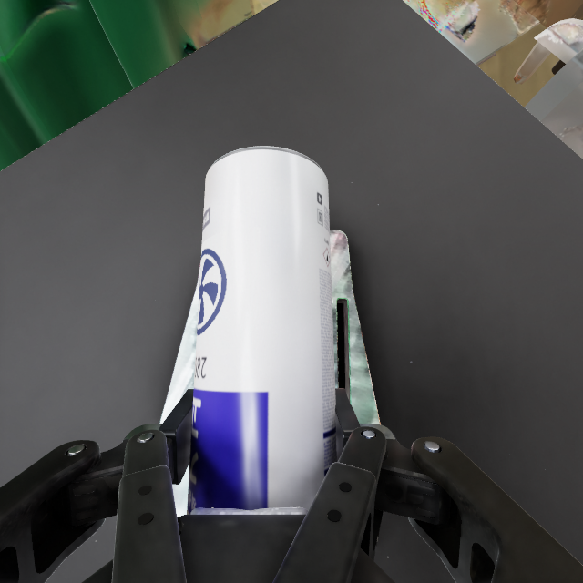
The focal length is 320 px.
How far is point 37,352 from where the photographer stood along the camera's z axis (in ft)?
0.908

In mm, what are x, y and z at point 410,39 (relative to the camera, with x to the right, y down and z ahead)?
(133, -281, 354)

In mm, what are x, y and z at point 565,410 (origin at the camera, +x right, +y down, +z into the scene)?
(231, 100, 268)

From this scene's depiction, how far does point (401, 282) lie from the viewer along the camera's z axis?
0.958ft

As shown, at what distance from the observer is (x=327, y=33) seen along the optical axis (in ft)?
1.167

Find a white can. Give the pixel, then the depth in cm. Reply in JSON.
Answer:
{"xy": [245, 244], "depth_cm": 12.2}

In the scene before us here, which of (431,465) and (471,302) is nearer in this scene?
(431,465)

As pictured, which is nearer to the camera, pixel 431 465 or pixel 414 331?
pixel 431 465

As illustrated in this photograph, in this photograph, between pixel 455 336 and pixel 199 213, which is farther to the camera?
pixel 199 213

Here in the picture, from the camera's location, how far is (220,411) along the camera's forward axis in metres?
0.111

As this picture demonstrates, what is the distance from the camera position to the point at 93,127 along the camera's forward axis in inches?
12.89

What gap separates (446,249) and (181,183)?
264mm

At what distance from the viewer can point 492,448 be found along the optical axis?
10.28 inches

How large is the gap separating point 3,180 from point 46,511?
1.158 ft

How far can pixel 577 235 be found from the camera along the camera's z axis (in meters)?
0.303

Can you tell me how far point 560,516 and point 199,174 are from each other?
429 millimetres

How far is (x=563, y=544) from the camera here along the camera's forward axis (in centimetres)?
24.6

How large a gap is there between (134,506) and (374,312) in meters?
0.243
